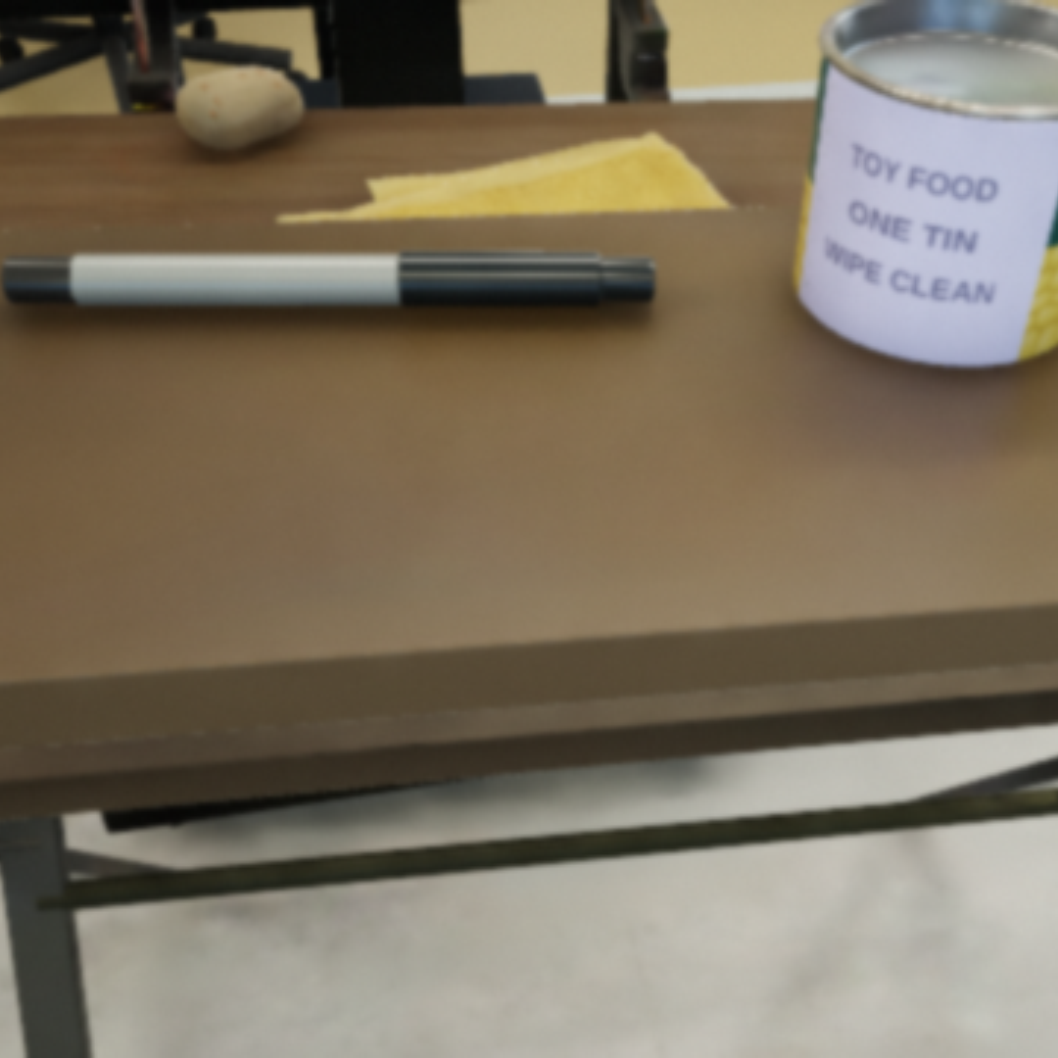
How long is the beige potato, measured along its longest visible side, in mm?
58 mm end to end.
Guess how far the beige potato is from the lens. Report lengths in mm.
Approximately 644 mm.
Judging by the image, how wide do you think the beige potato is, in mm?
Best guess: 35 mm.
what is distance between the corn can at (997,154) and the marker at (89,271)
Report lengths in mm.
They're about 184 mm apart.
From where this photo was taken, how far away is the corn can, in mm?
The corn can sits about 253 mm away.
